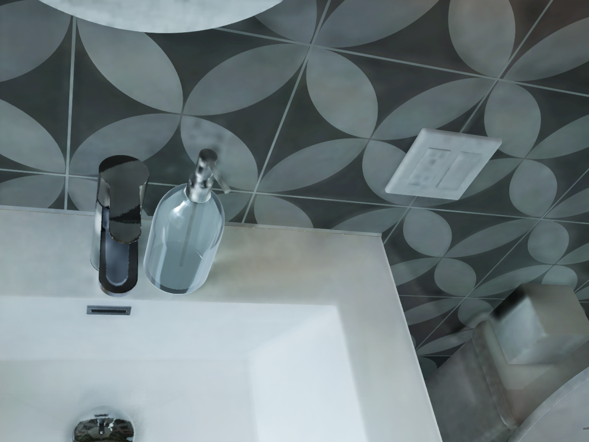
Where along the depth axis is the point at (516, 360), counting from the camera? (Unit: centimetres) 106.5
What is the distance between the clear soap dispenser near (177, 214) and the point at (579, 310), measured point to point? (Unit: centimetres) 77.0
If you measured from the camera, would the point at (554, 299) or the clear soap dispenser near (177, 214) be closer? clear soap dispenser near (177, 214)
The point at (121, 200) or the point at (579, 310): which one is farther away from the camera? point at (579, 310)
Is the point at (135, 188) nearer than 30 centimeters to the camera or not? No
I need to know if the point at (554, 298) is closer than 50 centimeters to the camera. No
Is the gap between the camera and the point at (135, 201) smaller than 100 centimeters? Yes
